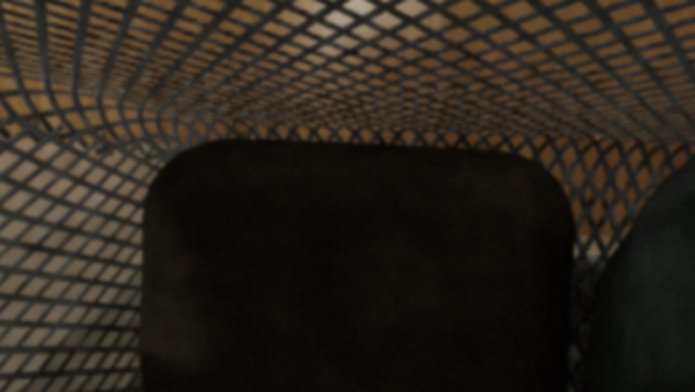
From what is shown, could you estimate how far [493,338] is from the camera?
14.3 centimetres

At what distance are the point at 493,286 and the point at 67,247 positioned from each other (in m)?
0.496

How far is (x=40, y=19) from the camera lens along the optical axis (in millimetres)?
85

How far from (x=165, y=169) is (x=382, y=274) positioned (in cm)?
4.7

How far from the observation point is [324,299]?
14.1 centimetres

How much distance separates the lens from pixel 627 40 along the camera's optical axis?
8.1 cm

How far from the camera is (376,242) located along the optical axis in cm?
13.7

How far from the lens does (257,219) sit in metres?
0.139

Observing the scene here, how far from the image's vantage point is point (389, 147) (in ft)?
0.486

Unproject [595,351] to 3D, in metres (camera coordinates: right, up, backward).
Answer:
(0.052, -0.032, -0.157)

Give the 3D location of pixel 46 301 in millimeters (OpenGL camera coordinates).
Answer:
(-61, -21, -146)

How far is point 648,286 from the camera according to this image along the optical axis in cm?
12.1

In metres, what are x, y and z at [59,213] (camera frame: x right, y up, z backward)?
(-0.265, -0.015, -0.660)

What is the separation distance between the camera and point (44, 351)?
0.486ft
